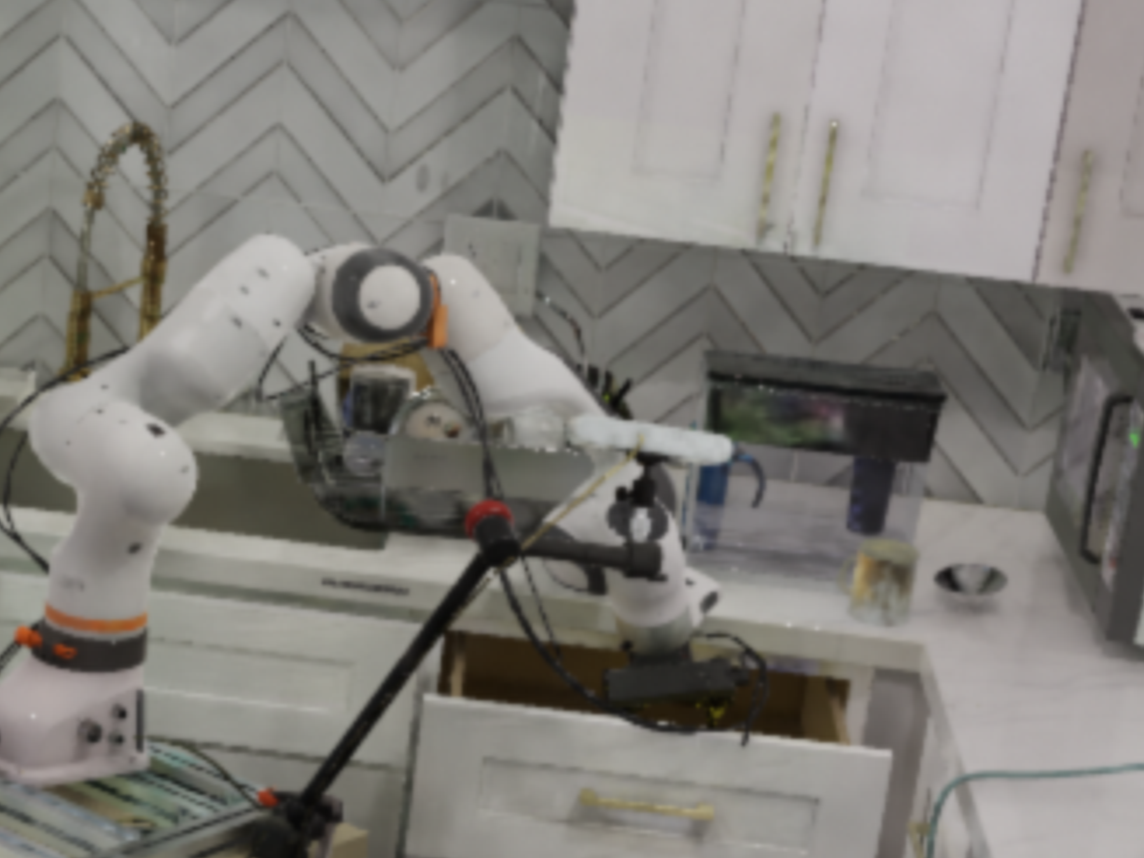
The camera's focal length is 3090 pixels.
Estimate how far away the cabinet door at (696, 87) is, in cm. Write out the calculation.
Real size ≈ 29.2 cm
Opposite edges: (567, 71), (807, 102)
Size in pixels = √((807 - 567)² + (102 - 71)²) = 242 px
Distance = focal length × real size / size in pixels = 3090 × 29.2 / 242 = 372.8 cm
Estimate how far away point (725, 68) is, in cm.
373.7
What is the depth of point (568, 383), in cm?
347.4
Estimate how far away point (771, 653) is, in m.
3.630
